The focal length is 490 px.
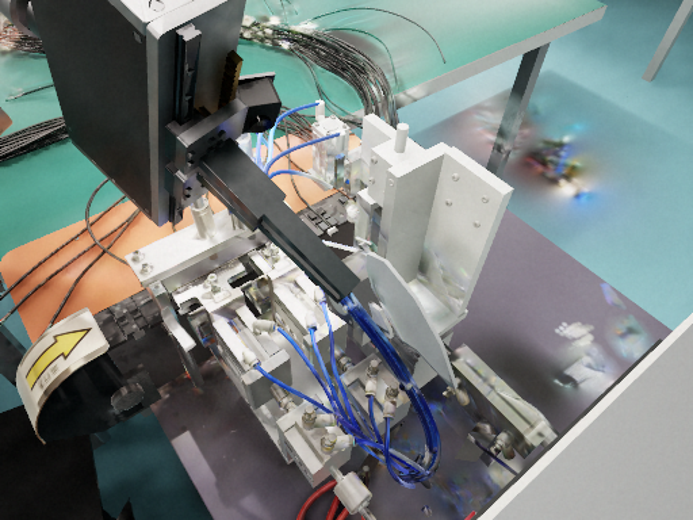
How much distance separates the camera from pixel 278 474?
1.835 feet

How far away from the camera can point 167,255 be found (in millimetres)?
491

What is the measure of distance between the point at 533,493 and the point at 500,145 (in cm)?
144.7

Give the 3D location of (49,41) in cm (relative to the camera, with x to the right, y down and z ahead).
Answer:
(-13.5, -10.0, 22.6)

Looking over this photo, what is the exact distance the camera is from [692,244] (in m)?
1.553

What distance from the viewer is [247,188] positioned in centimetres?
23.6

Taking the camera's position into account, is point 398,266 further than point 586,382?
No

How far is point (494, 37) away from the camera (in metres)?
1.019

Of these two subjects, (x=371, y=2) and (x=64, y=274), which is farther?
(x=371, y=2)

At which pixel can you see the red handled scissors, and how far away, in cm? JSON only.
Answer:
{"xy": [330, 486], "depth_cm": 54.8}

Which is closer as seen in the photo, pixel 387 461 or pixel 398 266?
pixel 387 461

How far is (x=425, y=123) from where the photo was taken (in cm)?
190.8

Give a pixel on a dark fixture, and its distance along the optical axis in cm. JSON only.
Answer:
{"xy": [130, 320], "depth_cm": 53.2}

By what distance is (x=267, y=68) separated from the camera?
0.907 m

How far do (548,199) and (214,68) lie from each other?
64.17 inches

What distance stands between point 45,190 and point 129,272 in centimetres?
22.5

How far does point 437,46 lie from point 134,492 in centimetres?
110.1

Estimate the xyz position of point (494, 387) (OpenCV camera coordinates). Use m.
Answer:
(0.140, 0.121, 0.467)

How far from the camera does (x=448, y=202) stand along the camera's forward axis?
0.451 meters
